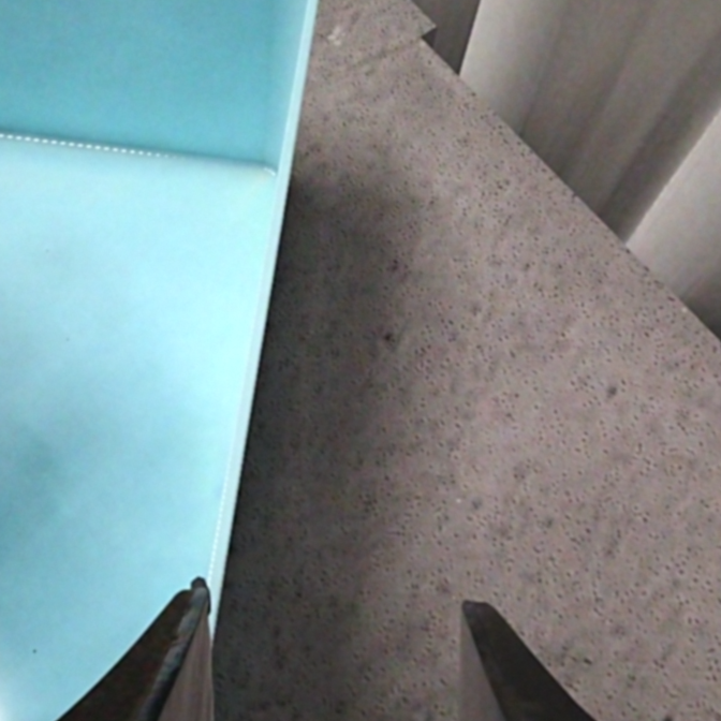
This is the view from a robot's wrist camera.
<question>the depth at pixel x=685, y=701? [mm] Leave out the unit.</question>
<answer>259</answer>
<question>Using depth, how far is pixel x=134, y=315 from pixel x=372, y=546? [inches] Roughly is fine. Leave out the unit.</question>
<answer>5</answer>
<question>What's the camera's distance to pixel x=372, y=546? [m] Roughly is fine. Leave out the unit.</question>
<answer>0.27</answer>
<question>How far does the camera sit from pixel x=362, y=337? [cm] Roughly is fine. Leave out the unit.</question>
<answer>31</answer>
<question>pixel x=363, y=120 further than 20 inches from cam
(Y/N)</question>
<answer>N.</answer>
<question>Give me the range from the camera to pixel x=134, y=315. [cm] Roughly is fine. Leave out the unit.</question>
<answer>30</answer>
